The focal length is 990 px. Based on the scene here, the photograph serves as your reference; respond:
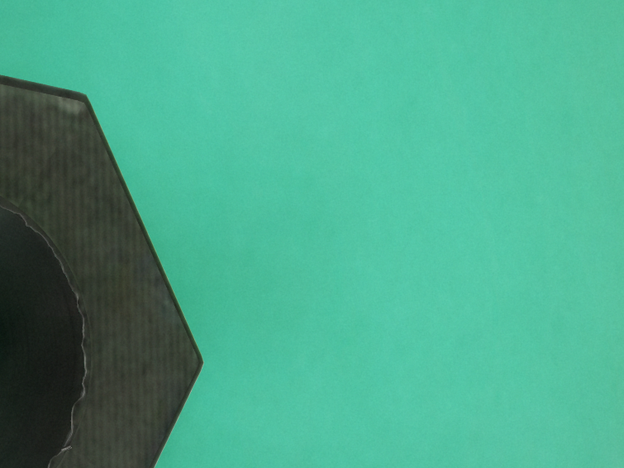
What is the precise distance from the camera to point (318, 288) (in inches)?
11.32

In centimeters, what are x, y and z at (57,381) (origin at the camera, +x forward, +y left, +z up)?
(16.1, 4.1, -2.4)

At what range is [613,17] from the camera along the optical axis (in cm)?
42.4

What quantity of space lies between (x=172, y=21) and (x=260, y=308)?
80 millimetres

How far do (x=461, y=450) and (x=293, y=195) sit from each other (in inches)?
4.21

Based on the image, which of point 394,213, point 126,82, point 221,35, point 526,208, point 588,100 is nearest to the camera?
point 126,82

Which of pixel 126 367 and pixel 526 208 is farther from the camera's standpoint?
pixel 526 208

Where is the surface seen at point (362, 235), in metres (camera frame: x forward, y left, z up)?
(0.302, -0.015, 0.000)

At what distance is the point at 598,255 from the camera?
1.304 ft

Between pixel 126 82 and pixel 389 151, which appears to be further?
pixel 389 151

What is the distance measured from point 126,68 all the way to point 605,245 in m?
0.230

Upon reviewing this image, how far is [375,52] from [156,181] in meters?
0.097

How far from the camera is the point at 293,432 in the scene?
275 millimetres

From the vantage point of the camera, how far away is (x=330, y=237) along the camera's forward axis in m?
0.293

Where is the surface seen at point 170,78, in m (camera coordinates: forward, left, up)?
(0.258, 0.037, 0.040)

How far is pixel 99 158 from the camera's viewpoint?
160 millimetres

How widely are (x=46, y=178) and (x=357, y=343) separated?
15.8 cm

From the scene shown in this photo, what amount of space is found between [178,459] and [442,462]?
104mm

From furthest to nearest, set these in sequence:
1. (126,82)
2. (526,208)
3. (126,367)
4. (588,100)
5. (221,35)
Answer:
(588,100) > (526,208) > (221,35) > (126,82) > (126,367)

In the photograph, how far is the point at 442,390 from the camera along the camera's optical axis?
1.055 feet

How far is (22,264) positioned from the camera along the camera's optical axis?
0.531 ft

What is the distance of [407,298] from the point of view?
314 millimetres

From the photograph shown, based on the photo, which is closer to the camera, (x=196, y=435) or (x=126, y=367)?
(x=126, y=367)
